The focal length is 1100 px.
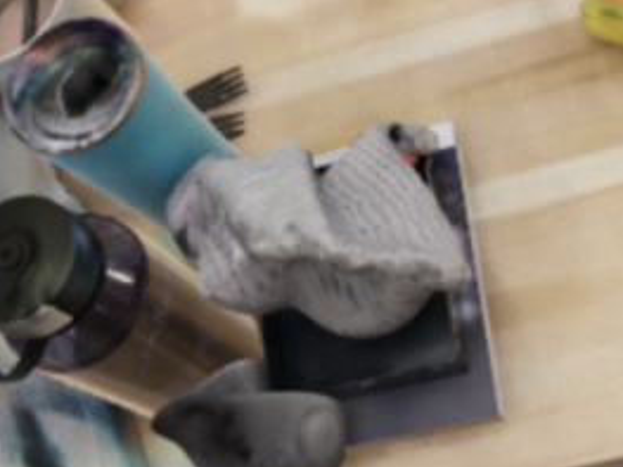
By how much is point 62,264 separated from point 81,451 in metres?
0.150

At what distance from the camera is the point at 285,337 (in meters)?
0.732

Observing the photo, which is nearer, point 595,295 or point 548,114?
point 595,295

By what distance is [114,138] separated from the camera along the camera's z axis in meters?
0.645

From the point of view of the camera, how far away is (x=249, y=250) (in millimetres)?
655

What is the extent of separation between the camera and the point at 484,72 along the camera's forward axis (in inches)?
30.27

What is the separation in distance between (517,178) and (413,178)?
0.118 metres

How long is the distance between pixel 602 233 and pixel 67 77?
0.341m

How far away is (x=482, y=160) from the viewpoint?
2.448 ft

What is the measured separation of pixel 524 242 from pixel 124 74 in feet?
0.883

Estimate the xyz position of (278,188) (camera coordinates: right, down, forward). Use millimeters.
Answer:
(-17, -26, 639)

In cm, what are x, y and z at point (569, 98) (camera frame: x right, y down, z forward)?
(17.6, -9.3, 73.8)

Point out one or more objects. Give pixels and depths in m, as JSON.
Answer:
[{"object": "gray knitted cloth", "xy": [375, 273], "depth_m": 0.607}, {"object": "light blue tumbler", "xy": [162, 141], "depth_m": 0.677}]

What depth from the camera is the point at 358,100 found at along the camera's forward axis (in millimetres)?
799

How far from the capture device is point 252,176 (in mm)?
651

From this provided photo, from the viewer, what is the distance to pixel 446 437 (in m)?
0.689
